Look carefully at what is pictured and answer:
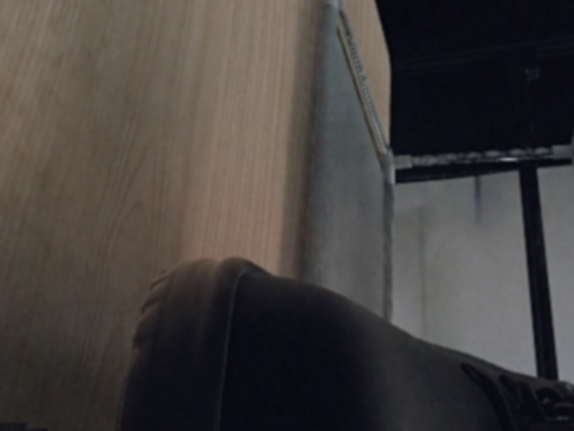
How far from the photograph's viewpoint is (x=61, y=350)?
197 mm

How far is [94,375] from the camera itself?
0.212 meters

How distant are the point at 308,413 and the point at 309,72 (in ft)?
1.312

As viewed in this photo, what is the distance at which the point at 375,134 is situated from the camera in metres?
0.710

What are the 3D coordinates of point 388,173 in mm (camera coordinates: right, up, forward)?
(106, 44, 750)

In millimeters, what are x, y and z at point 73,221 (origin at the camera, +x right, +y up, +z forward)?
(-62, -2, 206)

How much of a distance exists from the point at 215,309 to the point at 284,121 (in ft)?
1.015

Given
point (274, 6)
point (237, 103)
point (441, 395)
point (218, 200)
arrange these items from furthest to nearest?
point (274, 6)
point (237, 103)
point (218, 200)
point (441, 395)

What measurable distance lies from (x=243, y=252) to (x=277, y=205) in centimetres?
6.3

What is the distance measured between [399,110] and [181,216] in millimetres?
1622

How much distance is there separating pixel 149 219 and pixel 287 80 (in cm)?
20.4

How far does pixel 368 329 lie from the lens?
0.447ft

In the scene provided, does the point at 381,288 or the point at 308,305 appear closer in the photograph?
the point at 308,305

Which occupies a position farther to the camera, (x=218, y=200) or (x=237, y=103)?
(x=237, y=103)

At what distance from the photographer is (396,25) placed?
6.540 ft

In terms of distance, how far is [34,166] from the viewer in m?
0.190

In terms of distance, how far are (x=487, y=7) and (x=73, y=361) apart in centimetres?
189.5

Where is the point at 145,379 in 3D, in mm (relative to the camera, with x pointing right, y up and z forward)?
(-22, -26, 110)

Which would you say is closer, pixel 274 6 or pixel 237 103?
pixel 237 103

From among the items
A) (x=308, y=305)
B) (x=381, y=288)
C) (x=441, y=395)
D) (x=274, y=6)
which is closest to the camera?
(x=308, y=305)

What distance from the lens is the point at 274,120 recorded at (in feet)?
1.320

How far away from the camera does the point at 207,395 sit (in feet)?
0.342

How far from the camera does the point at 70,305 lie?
202mm
